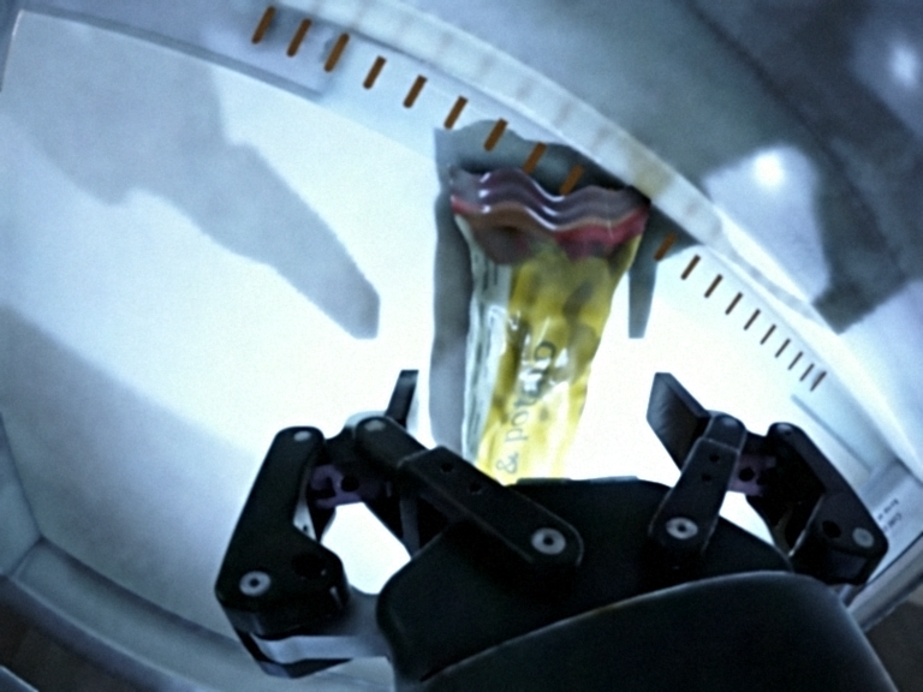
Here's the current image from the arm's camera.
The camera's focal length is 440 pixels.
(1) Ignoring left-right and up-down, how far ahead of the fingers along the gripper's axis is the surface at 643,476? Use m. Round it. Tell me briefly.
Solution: About 0.02 metres.
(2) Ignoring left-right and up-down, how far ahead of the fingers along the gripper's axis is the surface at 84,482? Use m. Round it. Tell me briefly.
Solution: About 0.02 metres.
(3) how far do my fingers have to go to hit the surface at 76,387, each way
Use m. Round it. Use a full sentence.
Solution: 0.26 metres left, 0.02 metres down and 0.01 metres forward to get there.
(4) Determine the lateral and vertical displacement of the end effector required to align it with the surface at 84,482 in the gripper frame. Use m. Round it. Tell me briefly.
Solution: Jog 0.31 metres left and 0.10 metres down.
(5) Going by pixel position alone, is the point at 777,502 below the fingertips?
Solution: Yes.
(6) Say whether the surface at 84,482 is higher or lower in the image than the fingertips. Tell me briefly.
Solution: The surface at 84,482 is lower in the image.
